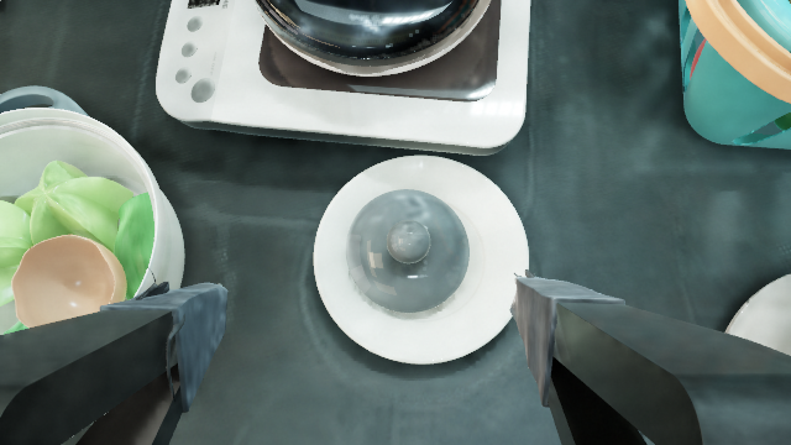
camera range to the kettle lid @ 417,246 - 28.5 centimetres
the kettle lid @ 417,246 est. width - 5.7 centimetres
